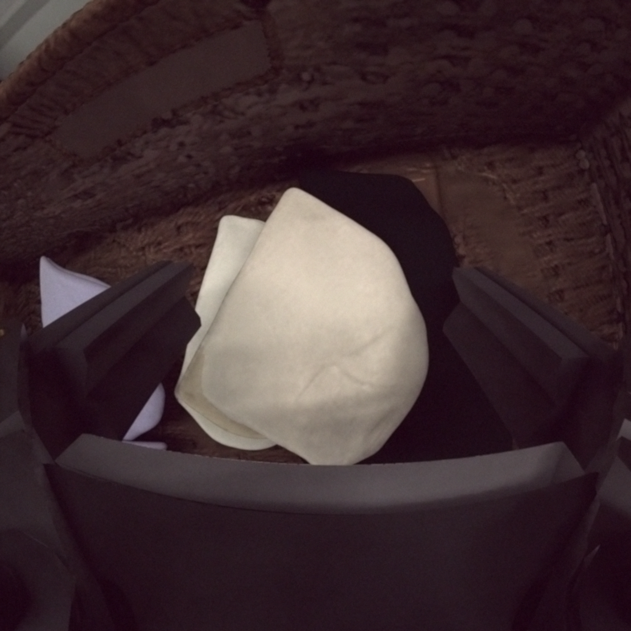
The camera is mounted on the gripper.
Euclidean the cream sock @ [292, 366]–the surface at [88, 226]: 147 mm
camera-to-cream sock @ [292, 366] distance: 108 mm
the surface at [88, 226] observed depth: 148 mm
